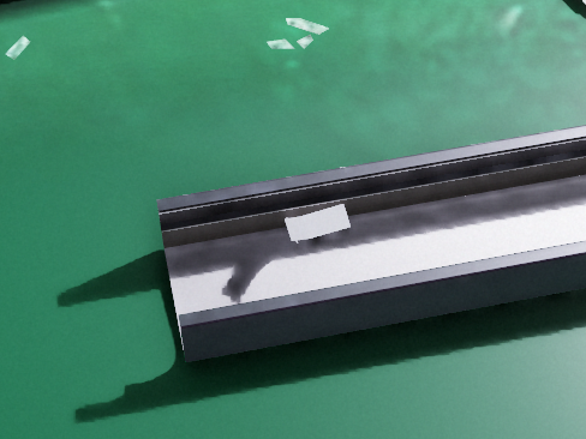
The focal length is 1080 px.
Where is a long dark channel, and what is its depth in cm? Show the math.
Location: (422, 221)
Endpoints: (430, 152), (457, 311)
Span in pixels = sqrt((457 - 430)^2 + (311 - 152)^2) = 161 px
Real span ≈ 7.0 cm
Depth = focal length * real span / span in pixels = 1080 * 7.0 / 161 = 47.0 cm
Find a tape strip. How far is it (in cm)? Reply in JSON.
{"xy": [338, 212], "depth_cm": 43.9}
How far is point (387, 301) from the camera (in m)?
0.440
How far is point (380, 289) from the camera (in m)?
0.427
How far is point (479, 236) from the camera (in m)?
0.484
